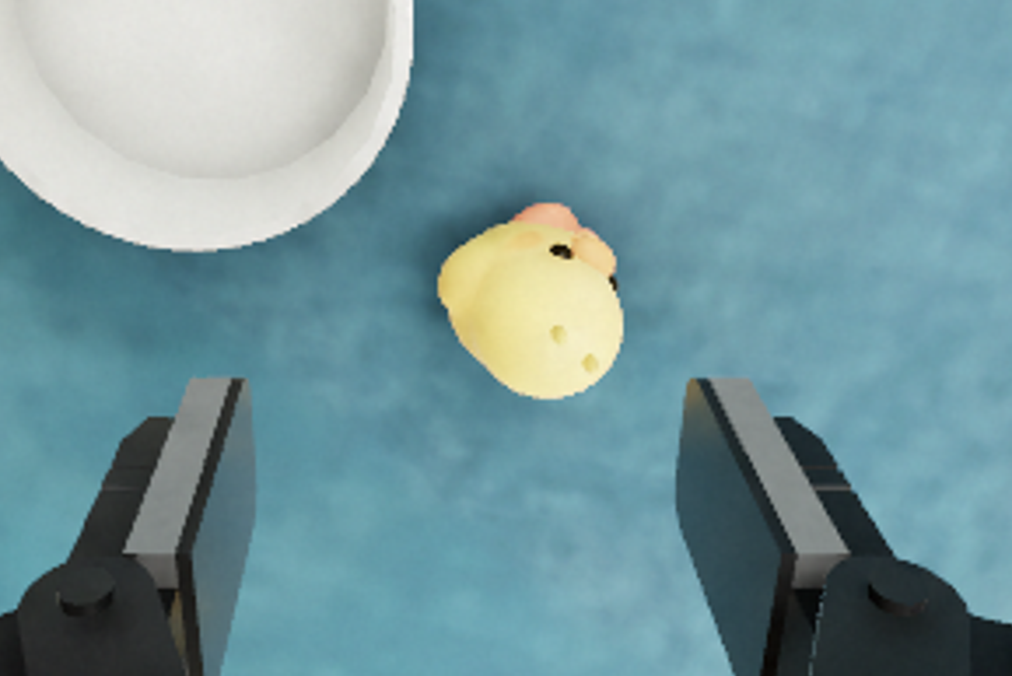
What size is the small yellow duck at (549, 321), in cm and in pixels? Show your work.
Actual span ≈ 3.5 cm
Endpoints: (497, 224), (585, 388)
Span in the image = √((585 - 497)² + (388 - 224)²) = 186 px
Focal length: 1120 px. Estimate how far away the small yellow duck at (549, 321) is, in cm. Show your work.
Distance from the camera = focal length × actual span / span in the image = 1120 × 3.5 / 186 = 21.1 cm
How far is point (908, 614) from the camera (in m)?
0.098
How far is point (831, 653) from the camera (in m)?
0.094
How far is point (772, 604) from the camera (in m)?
0.110
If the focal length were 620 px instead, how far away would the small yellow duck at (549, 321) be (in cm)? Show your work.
Distance from the camera = focal length × actual span / span in the image = 620 × 3.5 / 186 = 11.7 cm
